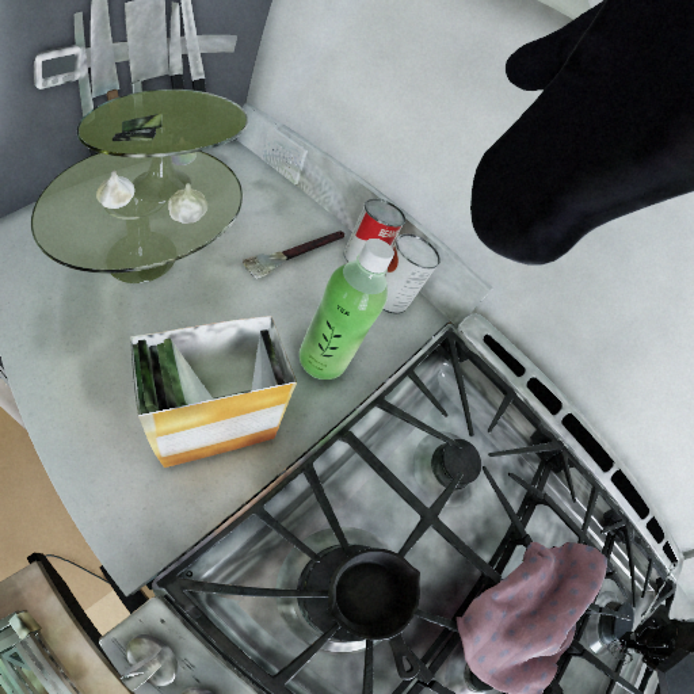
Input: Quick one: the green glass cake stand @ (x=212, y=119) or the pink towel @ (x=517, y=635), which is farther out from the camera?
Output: The green glass cake stand
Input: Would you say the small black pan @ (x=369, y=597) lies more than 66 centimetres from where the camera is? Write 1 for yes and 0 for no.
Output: 0
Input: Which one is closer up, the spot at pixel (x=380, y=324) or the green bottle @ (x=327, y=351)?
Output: The green bottle @ (x=327, y=351)
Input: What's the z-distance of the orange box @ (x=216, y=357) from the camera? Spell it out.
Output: Thirty-five centimetres
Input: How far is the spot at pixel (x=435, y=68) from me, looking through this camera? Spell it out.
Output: Forty-two centimetres
